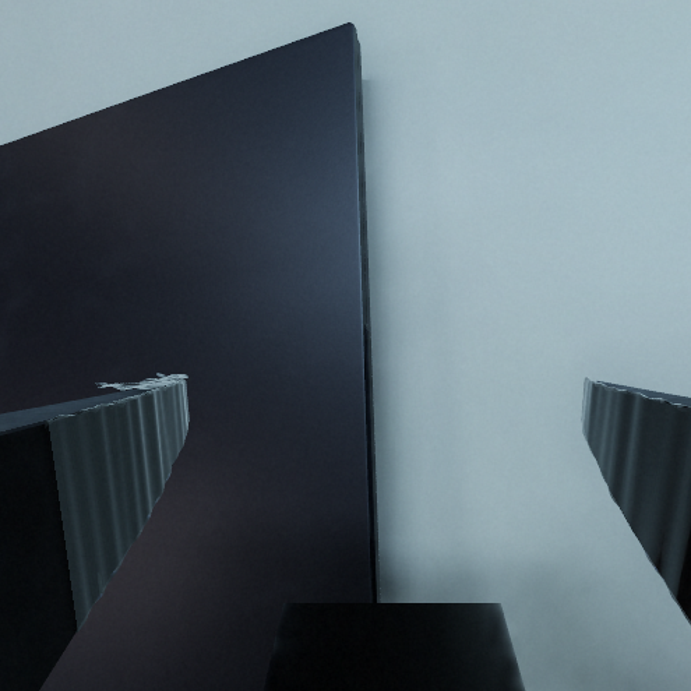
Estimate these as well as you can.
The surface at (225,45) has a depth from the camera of 269 millimetres.
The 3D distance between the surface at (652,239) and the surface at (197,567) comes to 188 millimetres.
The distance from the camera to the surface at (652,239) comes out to 158 millimetres.
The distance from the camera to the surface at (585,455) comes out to 154 millimetres.
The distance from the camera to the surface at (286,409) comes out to 174 millimetres.
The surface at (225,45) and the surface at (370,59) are 94 millimetres apart.
